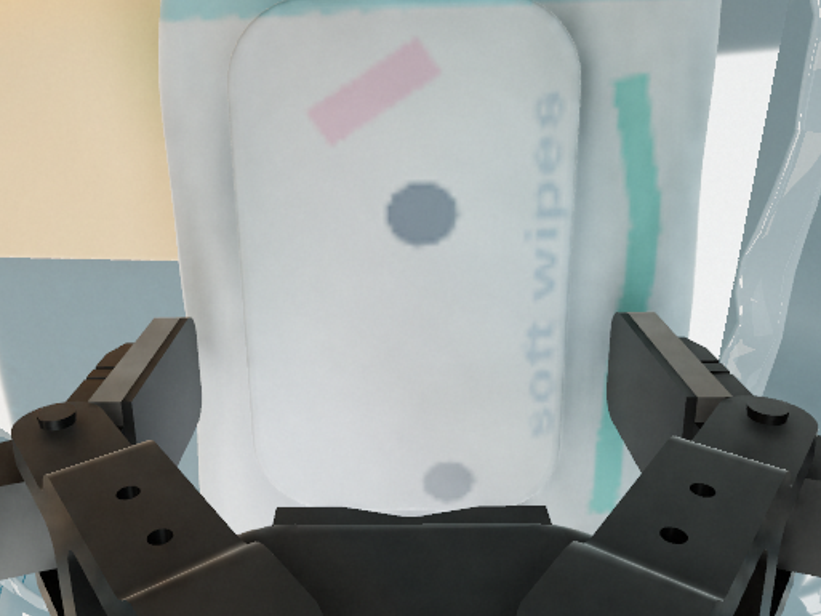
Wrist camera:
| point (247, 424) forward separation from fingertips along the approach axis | 0.5 cm |
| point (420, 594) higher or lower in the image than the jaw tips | lower |
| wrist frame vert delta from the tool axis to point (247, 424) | 2.0 cm down |
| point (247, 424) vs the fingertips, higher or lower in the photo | lower |
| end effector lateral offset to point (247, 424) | 3.3 cm to the left |
